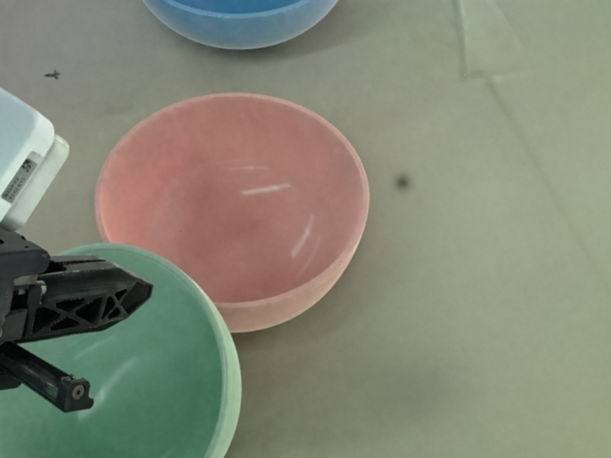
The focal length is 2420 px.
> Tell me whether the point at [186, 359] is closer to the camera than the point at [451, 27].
yep
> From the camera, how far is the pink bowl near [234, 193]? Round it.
1.2 m
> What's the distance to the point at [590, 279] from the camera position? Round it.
1.2 m
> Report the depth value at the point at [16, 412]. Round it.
1.1 m
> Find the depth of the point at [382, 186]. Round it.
1.3 m
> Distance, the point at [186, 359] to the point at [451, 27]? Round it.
0.3 m
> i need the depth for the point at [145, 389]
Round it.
1.2 m
